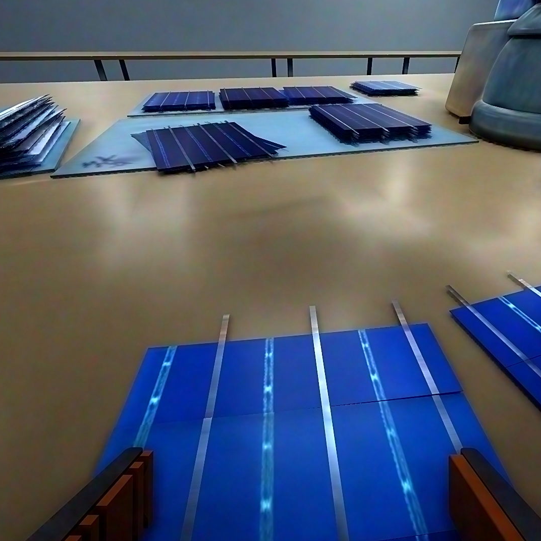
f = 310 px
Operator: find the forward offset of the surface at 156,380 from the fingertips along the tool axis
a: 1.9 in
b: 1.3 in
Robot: b
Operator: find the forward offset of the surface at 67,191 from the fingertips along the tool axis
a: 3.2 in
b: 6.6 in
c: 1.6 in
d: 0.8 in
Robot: b
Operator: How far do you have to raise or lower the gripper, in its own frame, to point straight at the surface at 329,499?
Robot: down by 0.3 in
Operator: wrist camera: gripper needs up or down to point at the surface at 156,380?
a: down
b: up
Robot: b
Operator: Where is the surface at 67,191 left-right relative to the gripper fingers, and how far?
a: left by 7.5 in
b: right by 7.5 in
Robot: a
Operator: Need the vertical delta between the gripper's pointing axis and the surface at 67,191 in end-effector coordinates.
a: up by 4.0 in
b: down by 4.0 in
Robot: a
